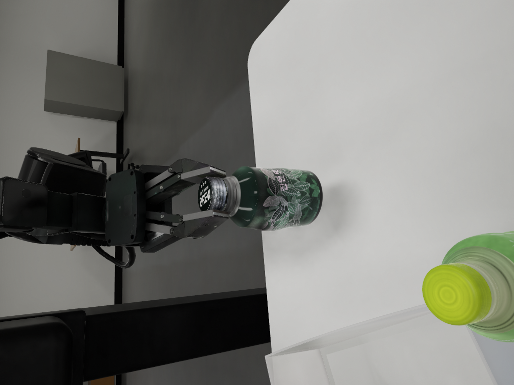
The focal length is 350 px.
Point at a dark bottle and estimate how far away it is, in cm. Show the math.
Pixel: (293, 203)
Opposite edges: (269, 231), (271, 167)
Size in the image = sqrt((271 - 269)^2 + (231 - 167)^2) = 64 px
Physical size ≈ 6.9 cm
Depth = focal length * physical size / size in the image = 350 * 6.9 / 64 = 37.7 cm
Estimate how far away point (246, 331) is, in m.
1.033
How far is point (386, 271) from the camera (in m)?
0.388
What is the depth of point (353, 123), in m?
0.441
